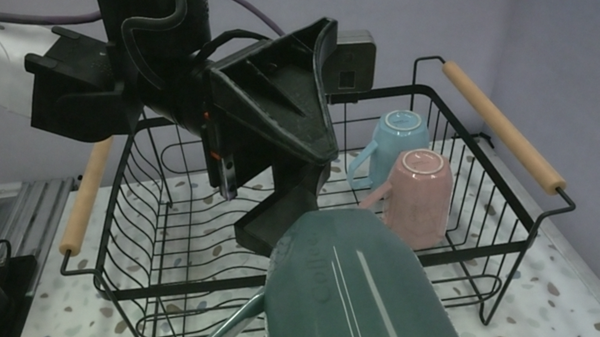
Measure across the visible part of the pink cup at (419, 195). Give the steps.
Actual size ≈ 9.2 cm
Opposite edges: (389, 173), (447, 217)
Size in the image = √((447 - 389)² + (217 - 173)²) = 73 px
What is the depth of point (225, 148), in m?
0.28
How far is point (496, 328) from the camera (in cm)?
52.4
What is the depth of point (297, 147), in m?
0.22
